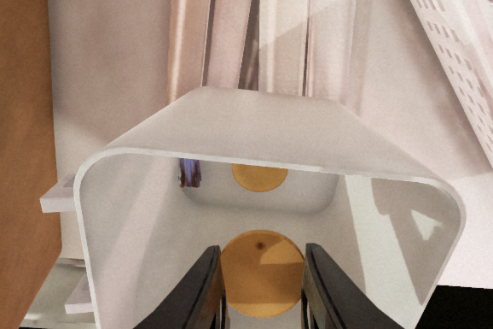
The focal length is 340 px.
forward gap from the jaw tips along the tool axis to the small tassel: 0.06 m
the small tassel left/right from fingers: 0.03 m to the left
